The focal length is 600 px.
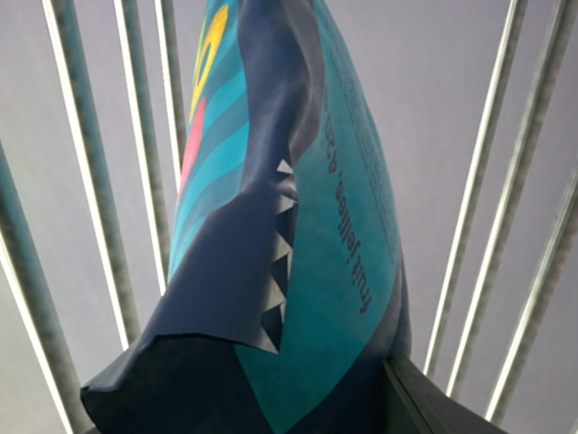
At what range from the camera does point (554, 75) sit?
231 millimetres

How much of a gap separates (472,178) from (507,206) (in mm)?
62

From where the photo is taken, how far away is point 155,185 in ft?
0.906

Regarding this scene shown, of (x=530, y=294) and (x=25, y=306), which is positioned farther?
(x=530, y=294)

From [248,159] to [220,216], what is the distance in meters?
0.020

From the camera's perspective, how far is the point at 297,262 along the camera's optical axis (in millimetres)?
94

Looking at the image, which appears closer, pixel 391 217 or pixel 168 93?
pixel 391 217

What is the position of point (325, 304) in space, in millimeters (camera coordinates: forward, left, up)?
(105, -6, -15)

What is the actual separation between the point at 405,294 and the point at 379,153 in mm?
37

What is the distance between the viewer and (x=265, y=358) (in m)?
0.096

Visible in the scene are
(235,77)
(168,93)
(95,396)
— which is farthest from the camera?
(168,93)

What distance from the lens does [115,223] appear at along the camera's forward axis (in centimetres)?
22.0

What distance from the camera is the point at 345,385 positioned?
0.388ft

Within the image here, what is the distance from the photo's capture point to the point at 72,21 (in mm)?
173

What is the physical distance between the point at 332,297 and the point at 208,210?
1.56 inches

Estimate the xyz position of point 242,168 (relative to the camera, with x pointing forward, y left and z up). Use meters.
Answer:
(0.075, 0.006, 0.006)

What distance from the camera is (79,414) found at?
0.628 feet

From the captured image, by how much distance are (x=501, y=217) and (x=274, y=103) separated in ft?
0.721

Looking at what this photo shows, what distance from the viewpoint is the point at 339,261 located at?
0.351 feet

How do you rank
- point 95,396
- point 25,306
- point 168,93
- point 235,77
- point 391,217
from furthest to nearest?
1. point 168,93
2. point 25,306
3. point 391,217
4. point 235,77
5. point 95,396

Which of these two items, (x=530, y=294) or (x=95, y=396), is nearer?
(x=95, y=396)

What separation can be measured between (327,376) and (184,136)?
23.5 centimetres

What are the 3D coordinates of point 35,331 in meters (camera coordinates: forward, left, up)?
(0.166, 0.070, -0.031)
